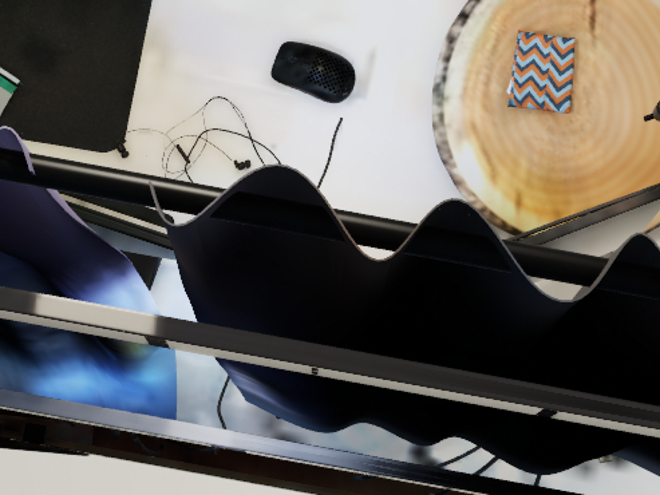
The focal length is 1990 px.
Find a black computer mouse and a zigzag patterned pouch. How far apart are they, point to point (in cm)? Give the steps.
Black computer mouse: pixel (296, 67), depth ~ 267.2 cm
Zigzag patterned pouch: pixel (544, 78), depth ~ 262.3 cm
Difference across the image ~ 32.9 cm
Depth difference = 267.2 - 262.3 = 4.9 cm
Distance = sqrt(difference across the image**2 + depth difference**2) = sqrt(32.9**2 + 4.9**2) = 33.3 cm
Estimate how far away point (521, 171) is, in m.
2.622
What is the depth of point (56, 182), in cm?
110.0
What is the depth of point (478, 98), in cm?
263.2
